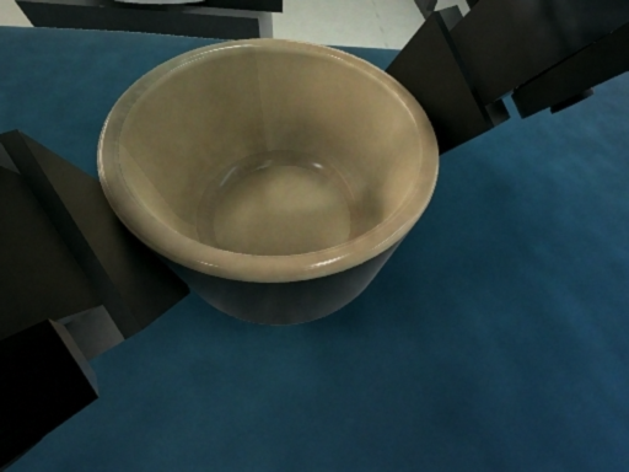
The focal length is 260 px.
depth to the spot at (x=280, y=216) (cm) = 7
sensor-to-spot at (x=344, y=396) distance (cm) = 7
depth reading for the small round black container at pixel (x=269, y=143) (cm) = 8
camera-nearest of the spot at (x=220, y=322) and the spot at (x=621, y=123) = spot at (x=220, y=322)
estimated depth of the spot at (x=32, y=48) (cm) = 13
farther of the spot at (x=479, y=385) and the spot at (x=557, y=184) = spot at (x=557, y=184)
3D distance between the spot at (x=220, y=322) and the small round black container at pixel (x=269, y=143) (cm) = 5
